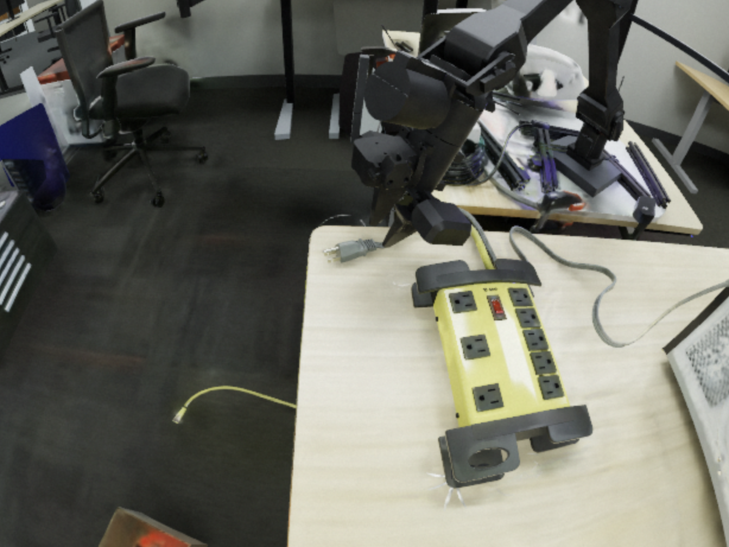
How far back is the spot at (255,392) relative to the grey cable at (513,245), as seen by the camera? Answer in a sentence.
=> With the grey cable at (513,245) set to zero depth, the spot at (255,392) sits at 684 millimetres.
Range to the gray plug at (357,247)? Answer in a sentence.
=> From the viewpoint of this photo, the gray plug at (357,247) is 500 millimetres away.
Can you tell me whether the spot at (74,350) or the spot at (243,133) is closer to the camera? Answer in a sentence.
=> Between the spot at (74,350) and the spot at (243,133), the one closer to the camera is the spot at (74,350).
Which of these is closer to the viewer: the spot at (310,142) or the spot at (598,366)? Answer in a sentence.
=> Between the spot at (310,142) and the spot at (598,366), the lens is nearest to the spot at (598,366).
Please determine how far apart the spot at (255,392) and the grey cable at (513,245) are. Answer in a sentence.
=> The actual distance between the spot at (255,392) and the grey cable at (513,245) is close to 973 millimetres.
